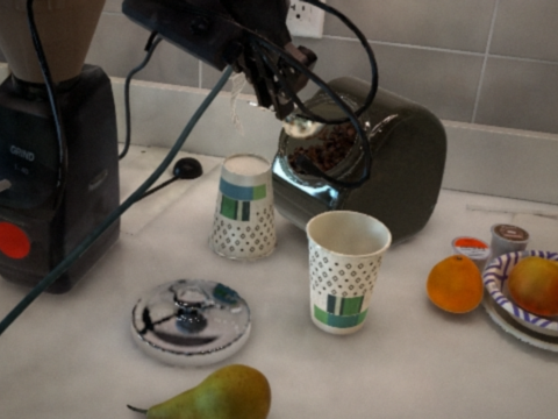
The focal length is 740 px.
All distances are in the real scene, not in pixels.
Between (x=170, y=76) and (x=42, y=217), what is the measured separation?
67.4 centimetres

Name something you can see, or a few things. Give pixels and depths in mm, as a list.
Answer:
- shiny round lid (170,335): 764 mm
- orange fruit (457,291): 826 mm

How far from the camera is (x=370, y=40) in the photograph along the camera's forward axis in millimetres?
1035

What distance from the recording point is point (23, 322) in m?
0.792

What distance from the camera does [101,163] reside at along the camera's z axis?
0.830 meters

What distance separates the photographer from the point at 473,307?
0.840 meters

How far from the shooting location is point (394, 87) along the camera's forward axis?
1063 millimetres

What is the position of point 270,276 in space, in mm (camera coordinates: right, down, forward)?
(-11, 81, 894)

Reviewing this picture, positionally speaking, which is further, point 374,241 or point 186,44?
point 374,241

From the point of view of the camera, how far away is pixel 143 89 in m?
1.118

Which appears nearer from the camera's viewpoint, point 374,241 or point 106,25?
point 374,241

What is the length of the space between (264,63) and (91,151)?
22.1 centimetres

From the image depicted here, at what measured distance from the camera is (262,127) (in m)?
1.113

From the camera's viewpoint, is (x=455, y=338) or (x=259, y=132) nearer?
(x=455, y=338)

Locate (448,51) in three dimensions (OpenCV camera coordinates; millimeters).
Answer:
(232, -216, 1023)

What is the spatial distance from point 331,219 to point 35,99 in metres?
0.339

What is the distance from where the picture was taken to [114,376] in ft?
2.406

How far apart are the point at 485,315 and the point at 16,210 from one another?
584mm
